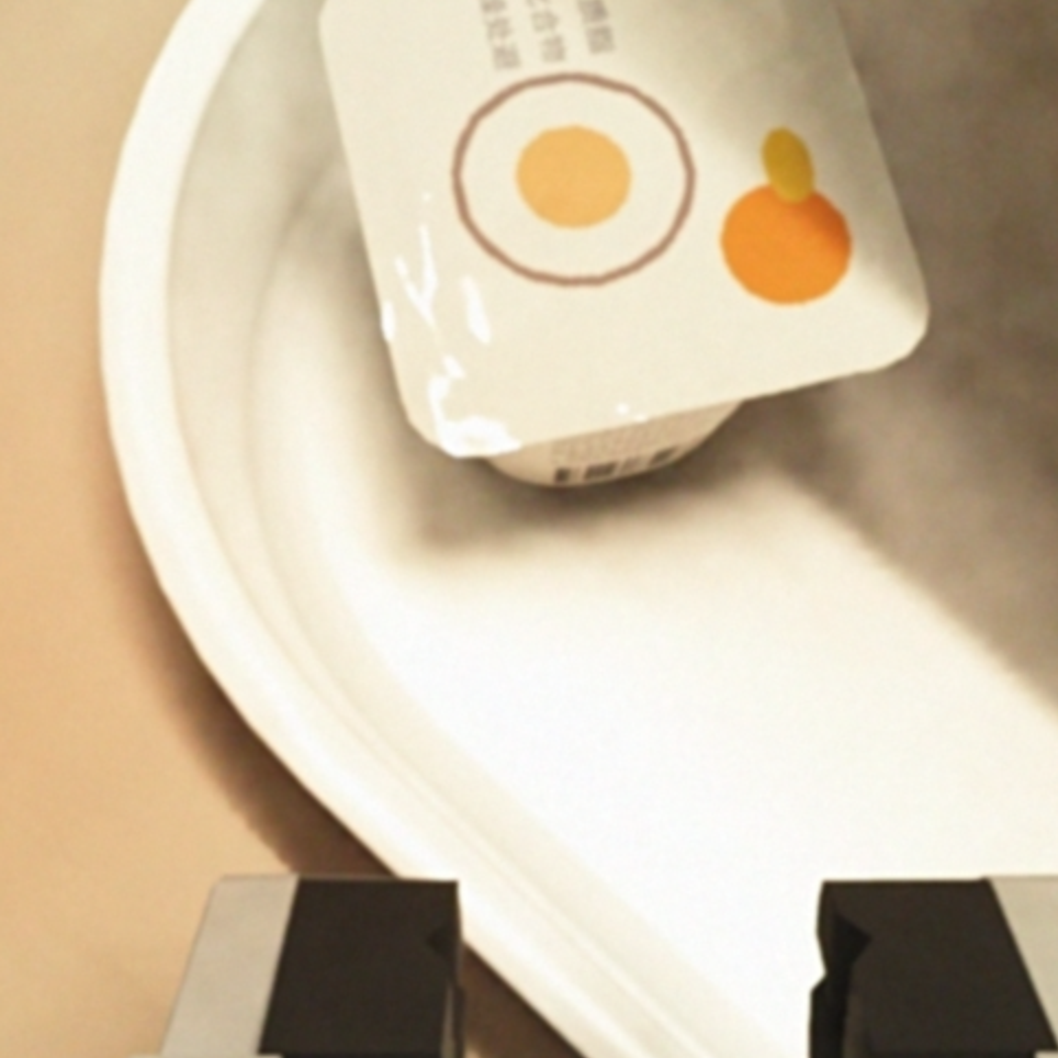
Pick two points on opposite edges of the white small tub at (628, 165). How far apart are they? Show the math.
Real size ≈ 6.3 cm
Edge pixels: (368, 250), (875, 136)
Apparent size = √((875 − 368)² + (250 − 136)²) = 520 px
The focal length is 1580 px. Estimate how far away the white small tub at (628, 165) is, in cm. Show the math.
Distance from the camera = focal length × real size ÷ apparent size = 1580 × 6.3 ÷ 520 = 19.1 cm
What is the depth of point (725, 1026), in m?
0.220
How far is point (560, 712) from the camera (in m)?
0.232
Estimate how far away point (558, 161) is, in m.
0.189
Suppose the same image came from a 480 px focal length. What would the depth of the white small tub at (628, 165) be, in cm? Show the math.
Distance from the camera = focal length × real size ÷ apparent size = 480 × 6.3 ÷ 520 = 5.8 cm
